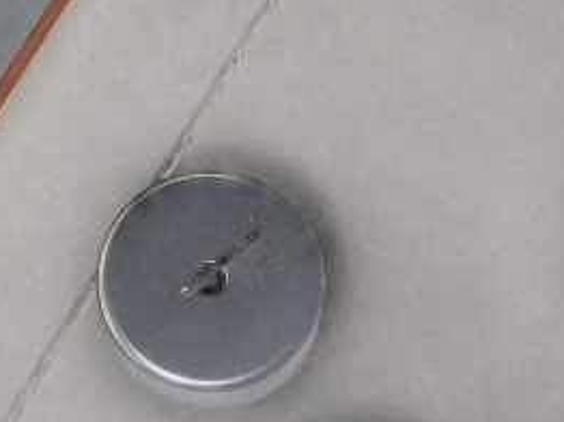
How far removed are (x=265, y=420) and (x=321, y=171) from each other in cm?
2.9

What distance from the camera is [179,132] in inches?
19.92

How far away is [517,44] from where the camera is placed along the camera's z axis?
509 mm

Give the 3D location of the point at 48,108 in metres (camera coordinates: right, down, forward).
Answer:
(-0.026, -0.011, 0.507)

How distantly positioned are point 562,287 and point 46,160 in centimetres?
5.9

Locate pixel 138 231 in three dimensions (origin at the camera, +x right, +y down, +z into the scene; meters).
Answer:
(-0.015, 0.002, 0.488)

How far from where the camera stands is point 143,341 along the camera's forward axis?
0.486 metres

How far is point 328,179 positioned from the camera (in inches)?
19.89

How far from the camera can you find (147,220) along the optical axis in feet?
1.603

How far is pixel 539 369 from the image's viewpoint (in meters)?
0.502

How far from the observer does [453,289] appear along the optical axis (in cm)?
50.3

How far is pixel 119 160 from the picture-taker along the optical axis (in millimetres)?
505

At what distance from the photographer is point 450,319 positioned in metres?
0.503

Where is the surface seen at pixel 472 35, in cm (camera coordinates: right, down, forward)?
(2.1, -2.0, 50.9)
